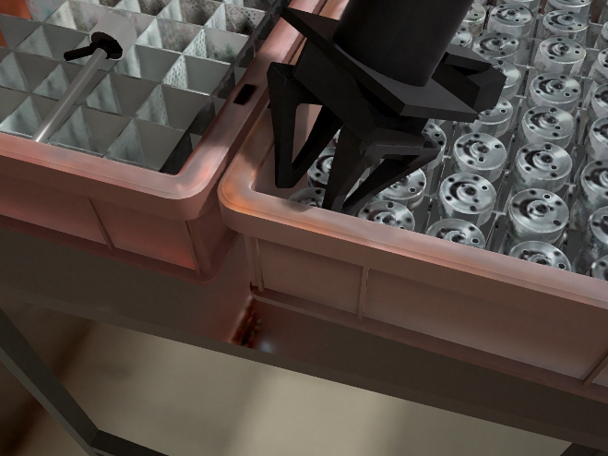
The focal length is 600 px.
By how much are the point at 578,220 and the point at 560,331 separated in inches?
4.04

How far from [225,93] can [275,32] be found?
88mm

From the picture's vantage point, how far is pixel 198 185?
347mm

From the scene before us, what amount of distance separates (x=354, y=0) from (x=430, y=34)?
0.04m

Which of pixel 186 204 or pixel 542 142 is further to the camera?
pixel 542 142

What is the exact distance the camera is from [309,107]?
420 millimetres

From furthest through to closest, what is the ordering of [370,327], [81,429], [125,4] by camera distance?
[81,429] → [125,4] → [370,327]

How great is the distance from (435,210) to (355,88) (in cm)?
16.1

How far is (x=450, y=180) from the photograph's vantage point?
39.0cm

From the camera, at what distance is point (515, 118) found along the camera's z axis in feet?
1.59

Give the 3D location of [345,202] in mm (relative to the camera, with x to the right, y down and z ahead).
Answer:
(25, -15, 356)

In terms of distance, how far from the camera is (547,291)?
29.7 cm

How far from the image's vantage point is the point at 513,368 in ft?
1.25

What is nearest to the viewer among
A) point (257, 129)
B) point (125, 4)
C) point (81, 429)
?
point (257, 129)

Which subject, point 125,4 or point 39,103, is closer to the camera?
point 39,103

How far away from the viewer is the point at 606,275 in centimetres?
33.8

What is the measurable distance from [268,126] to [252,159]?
0.097ft

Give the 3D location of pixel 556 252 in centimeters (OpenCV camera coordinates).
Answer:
(14.9, 1.4, 35.0)

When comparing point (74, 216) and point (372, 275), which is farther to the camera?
point (74, 216)

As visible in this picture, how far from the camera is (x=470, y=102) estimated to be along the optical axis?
373mm

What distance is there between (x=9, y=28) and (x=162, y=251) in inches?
12.01

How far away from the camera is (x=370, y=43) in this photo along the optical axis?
11.56 inches

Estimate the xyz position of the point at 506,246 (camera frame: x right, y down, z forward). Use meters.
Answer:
(0.135, 0.013, 0.396)
